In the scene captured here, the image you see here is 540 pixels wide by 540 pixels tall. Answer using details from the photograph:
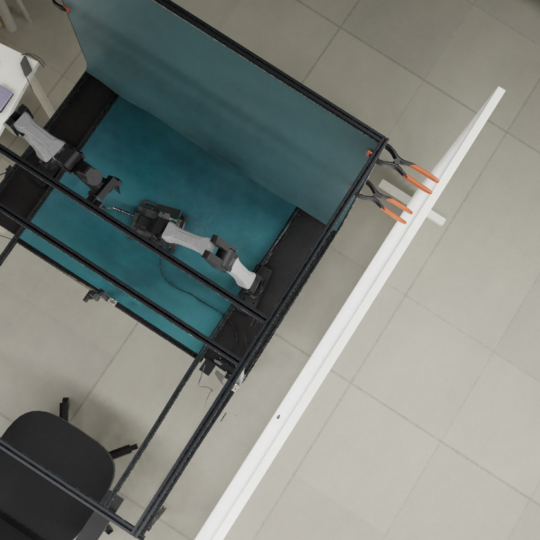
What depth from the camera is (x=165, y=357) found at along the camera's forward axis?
156.85 inches

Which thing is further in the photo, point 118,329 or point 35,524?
point 118,329

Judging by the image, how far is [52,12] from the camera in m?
4.272

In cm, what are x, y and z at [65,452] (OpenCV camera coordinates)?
(-82.4, 73.6, 342.0)

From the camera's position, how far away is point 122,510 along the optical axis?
12.630 ft

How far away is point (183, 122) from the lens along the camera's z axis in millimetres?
3332

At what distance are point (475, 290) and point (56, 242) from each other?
2412 millimetres

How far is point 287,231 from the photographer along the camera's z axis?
10.990 ft

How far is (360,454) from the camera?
394.1cm

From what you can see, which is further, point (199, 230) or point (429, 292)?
point (429, 292)

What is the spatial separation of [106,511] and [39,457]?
4.451 ft

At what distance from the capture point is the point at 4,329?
3.975 m

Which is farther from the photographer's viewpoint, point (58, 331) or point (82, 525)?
point (58, 331)

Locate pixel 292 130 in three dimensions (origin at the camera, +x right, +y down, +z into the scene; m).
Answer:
(0.070, -0.445, 2.708)

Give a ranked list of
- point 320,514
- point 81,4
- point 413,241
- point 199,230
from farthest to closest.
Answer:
point 413,241 > point 320,514 > point 199,230 > point 81,4

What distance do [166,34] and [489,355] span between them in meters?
2.290

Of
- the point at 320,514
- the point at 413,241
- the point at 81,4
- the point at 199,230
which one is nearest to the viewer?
the point at 81,4

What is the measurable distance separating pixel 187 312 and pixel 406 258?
1.308 metres

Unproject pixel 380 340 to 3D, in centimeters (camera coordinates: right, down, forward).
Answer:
(53.1, 33.5, 404.3)

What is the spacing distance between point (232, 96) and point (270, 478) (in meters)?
1.917

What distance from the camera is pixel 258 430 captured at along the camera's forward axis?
155.15 inches

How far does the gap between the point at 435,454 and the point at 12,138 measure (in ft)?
8.308

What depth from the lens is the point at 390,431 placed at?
396.6 cm
